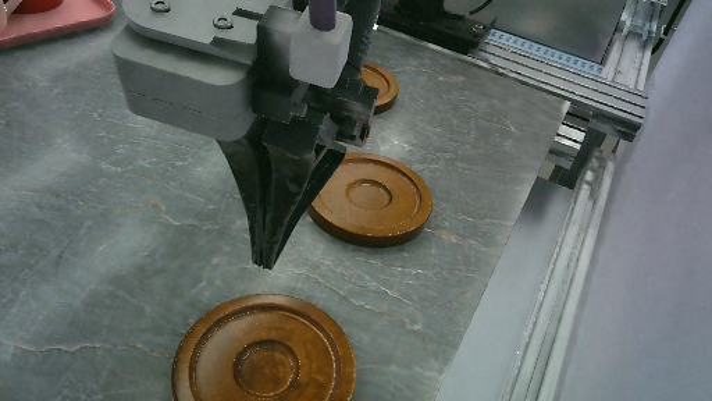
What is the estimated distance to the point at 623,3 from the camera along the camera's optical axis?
0.980 m

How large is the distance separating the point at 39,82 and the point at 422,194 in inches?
15.36

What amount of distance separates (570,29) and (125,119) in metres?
0.668

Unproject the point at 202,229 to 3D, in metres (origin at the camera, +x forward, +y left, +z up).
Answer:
(0.421, 0.119, -0.022)

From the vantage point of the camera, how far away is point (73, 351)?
1.082 ft

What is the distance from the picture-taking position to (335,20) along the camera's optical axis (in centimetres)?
15.3

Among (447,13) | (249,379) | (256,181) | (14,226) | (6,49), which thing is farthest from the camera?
(447,13)

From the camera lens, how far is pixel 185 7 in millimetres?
168

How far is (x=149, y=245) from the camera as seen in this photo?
15.79 inches

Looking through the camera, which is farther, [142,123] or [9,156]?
[142,123]

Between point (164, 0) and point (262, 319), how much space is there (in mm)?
235

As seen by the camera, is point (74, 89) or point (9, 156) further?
point (74, 89)

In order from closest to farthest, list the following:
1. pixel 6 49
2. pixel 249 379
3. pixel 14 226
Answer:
1. pixel 249 379
2. pixel 14 226
3. pixel 6 49

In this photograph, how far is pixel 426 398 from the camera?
1.119 ft

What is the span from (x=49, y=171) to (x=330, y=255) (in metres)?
0.240

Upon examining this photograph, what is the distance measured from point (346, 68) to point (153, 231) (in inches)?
9.37

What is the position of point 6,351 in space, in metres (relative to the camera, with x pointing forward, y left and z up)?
(0.323, 0.208, -0.090)

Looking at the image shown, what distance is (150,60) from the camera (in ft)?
0.521

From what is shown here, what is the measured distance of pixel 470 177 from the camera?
52.4 centimetres

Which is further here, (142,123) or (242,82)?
(142,123)

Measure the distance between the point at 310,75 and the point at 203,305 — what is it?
252 mm

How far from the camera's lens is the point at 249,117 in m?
0.176

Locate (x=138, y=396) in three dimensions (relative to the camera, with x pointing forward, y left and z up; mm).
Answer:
(315, 126, -113)
